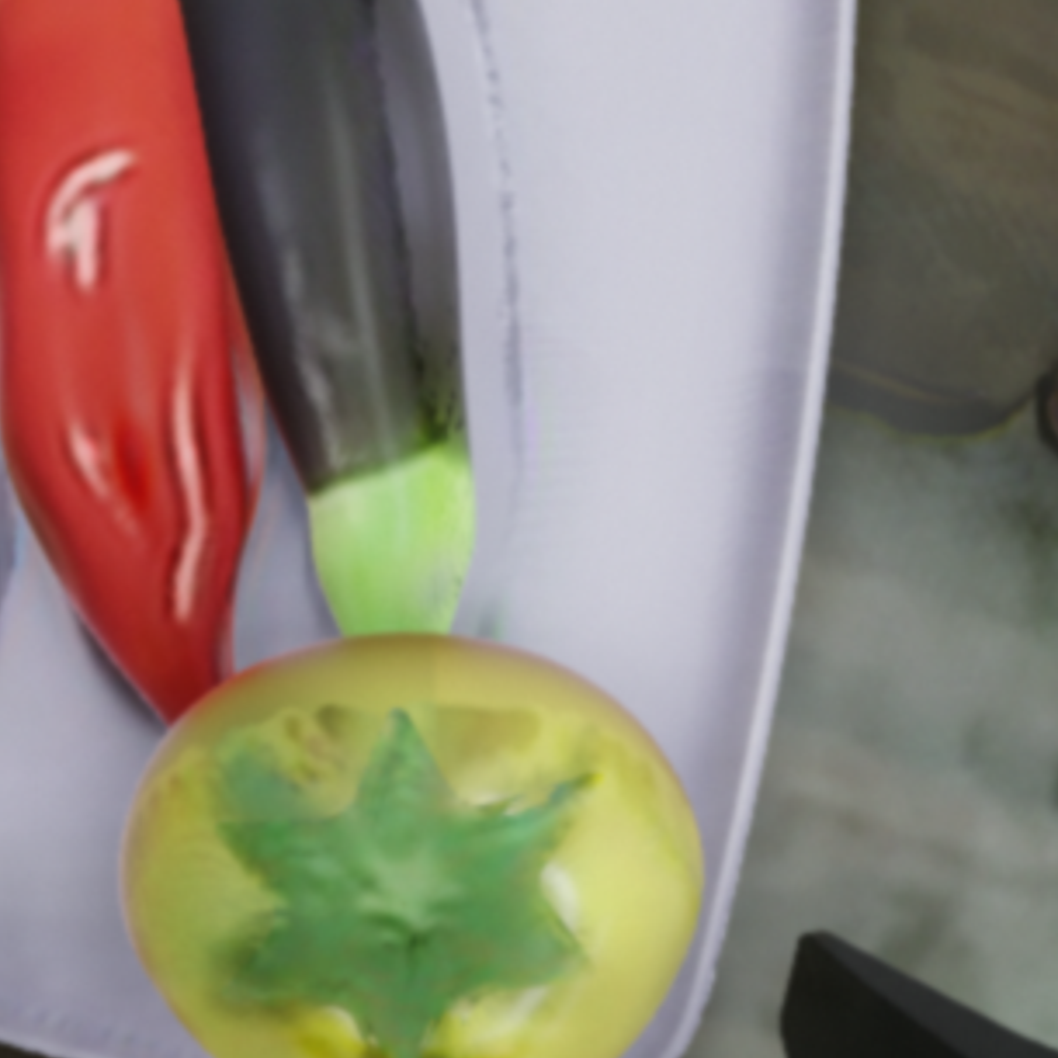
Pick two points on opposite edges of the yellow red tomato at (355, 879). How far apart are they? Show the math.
Physical span: about 6.9 cm
Endpoints: (117, 879), (704, 879)
Span in pixels = 704 - 117 = 587 px
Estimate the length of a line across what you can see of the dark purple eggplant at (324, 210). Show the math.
Physical span: about 3.4 cm
Endpoints: (222, 232), (453, 183)
Span in pixels = sqrt((453 - 222)^2 + (232 - 183)^2) = 236 px
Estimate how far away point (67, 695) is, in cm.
17.3
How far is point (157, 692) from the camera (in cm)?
16.2
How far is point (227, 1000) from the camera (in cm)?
11.7
